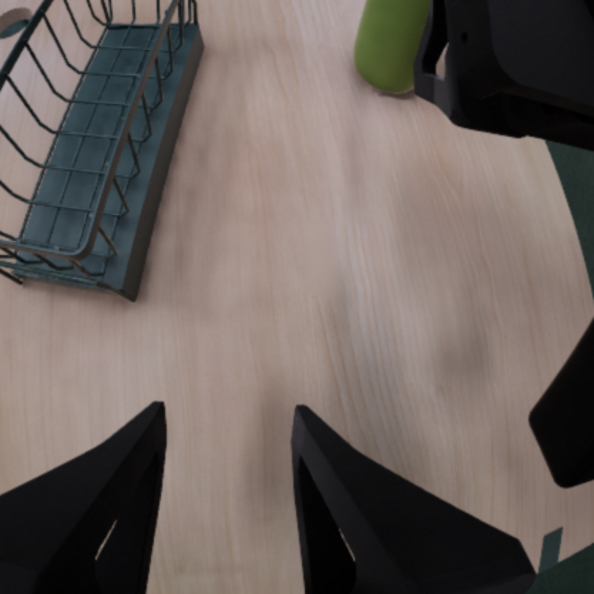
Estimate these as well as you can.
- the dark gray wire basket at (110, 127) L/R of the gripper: left
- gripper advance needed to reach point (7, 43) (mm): 302
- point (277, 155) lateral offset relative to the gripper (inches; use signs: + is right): 1.2
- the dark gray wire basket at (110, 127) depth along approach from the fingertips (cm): 21.1
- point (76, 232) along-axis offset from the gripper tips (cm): 16.2
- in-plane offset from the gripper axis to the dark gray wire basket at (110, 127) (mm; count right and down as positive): (-90, -74)
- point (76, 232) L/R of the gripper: left
